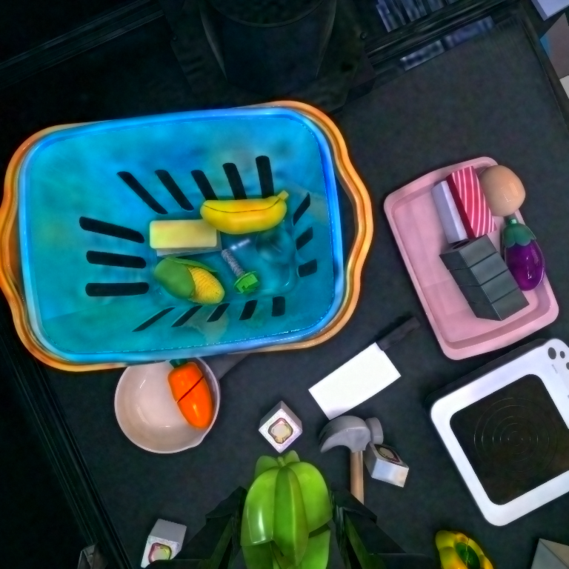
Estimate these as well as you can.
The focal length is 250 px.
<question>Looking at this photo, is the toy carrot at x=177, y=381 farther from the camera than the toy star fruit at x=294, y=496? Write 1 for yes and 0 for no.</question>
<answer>1</answer>
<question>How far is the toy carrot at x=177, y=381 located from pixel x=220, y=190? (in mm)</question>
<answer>215</answer>
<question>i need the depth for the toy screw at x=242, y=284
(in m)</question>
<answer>0.284</answer>
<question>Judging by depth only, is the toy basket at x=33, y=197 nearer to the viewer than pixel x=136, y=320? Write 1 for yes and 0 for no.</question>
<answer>1</answer>
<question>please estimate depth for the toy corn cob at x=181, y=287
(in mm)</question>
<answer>264</answer>
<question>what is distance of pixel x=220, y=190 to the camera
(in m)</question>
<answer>0.272</answer>
